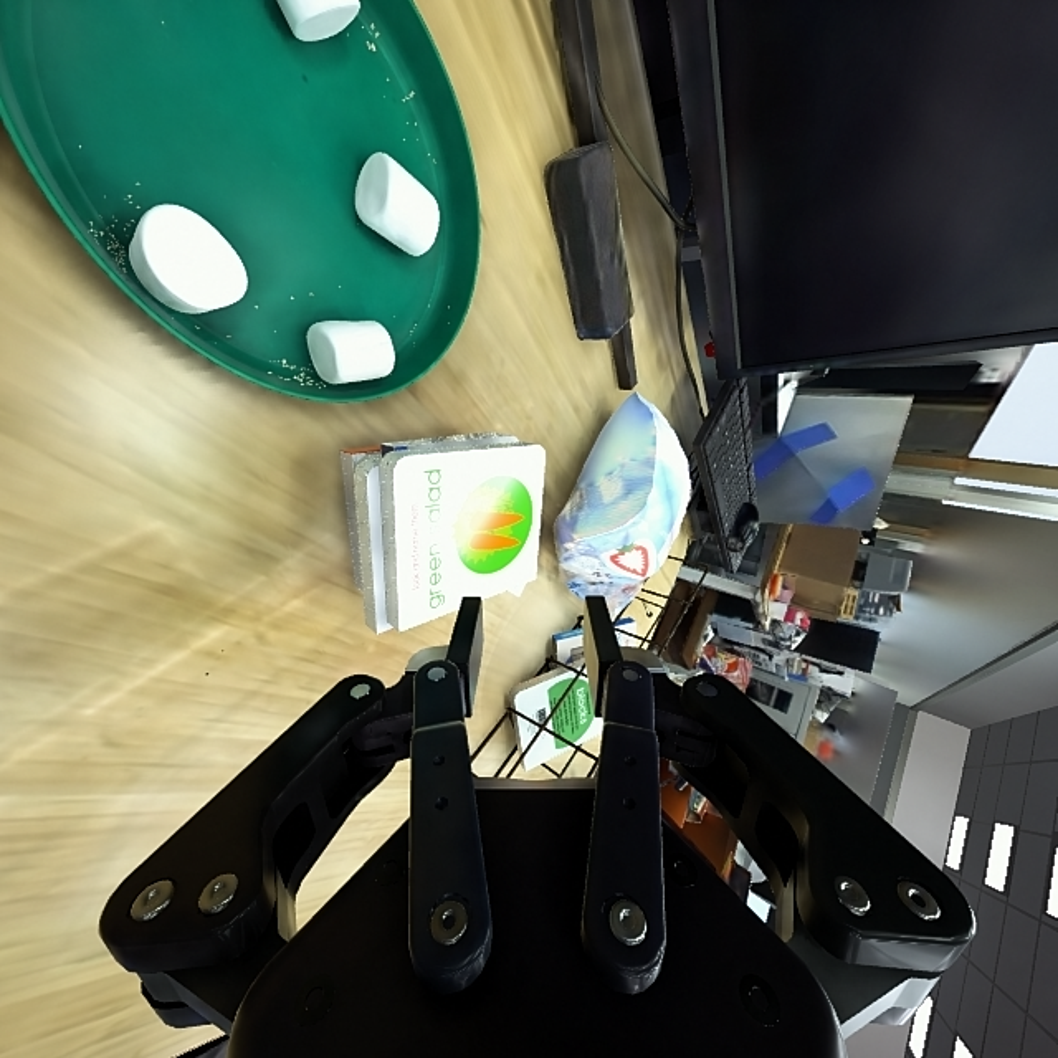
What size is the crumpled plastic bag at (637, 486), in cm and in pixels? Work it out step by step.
Physical size ≈ 18.9 cm
Edges: (580, 599), (669, 424)
Apparent size = √((669 - 580)² + (599 - 424)²) = 196 px
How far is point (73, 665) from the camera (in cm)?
17.3
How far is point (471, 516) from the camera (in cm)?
23.0
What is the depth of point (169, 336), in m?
0.17
